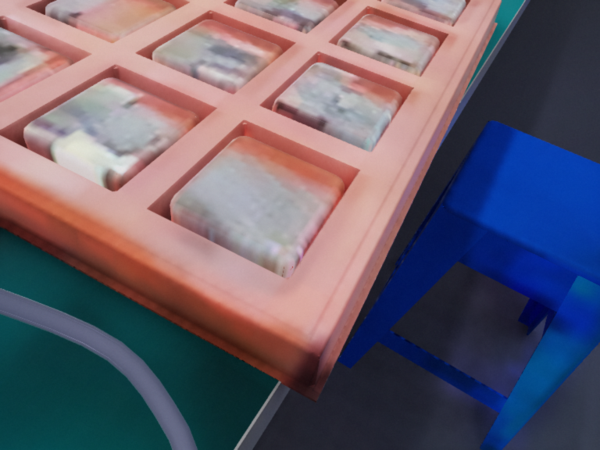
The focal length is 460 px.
How far off is pixel [173, 34] from pixel [326, 34]? I need it in cm. Answer in JSON.
=> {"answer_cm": 8.2}
Which is closer to the camera if you compare pixel [326, 34] and pixel [246, 342]? Answer in JSON.
=> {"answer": "pixel [246, 342]"}
how far is pixel [376, 112] from pixel [385, 97] in real life
I need it in cm. Answer in JSON.
=> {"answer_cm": 1.5}
Give an estimate of the distance between pixel [246, 342] and pixel [232, 91]. I need it in cm. Answer in JSON.
=> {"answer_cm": 12.2}
How far is pixel [385, 97] from where the picture was taken? I need it in cm. Answer in JSON.
=> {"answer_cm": 22.0}
